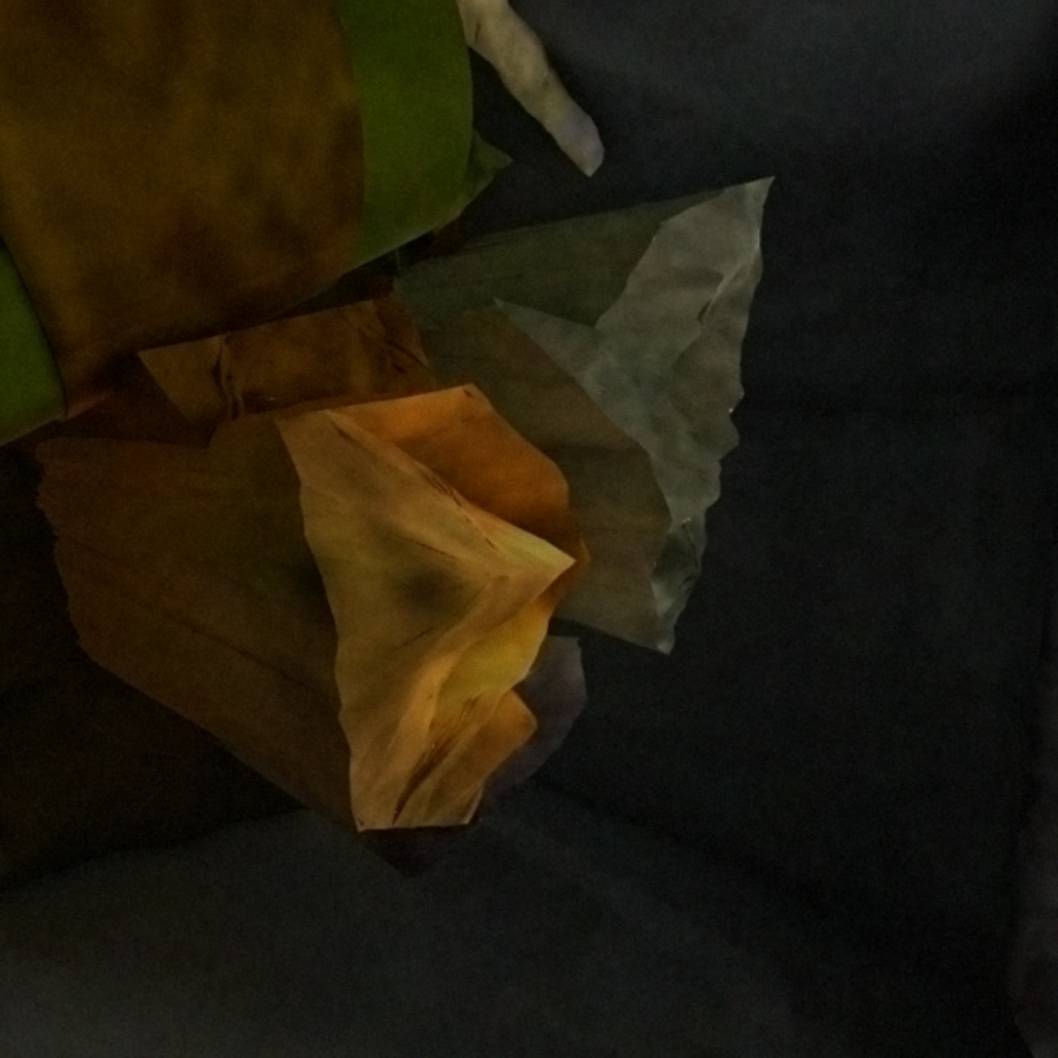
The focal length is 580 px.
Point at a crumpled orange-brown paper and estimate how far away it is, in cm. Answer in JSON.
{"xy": [375, 639], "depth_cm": 6.8}
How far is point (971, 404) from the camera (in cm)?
28.7
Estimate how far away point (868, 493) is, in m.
0.30
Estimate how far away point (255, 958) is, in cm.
14.2
